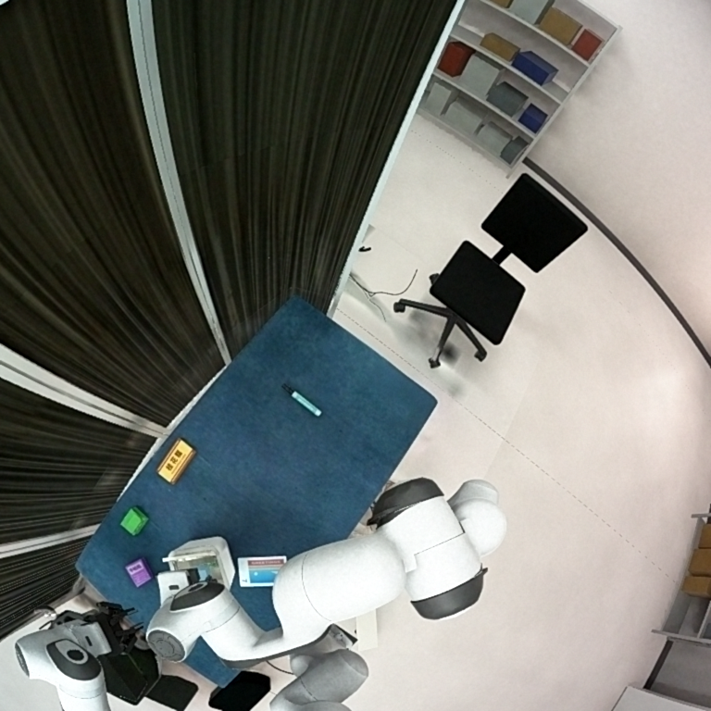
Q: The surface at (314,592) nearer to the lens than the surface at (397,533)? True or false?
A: True
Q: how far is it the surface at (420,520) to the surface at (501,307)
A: 58.3 in
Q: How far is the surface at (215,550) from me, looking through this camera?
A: 29.0 in
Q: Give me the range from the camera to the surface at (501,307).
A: 66.2 in
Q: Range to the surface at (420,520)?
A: 16.9 in
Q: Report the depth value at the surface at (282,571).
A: 16.2 in
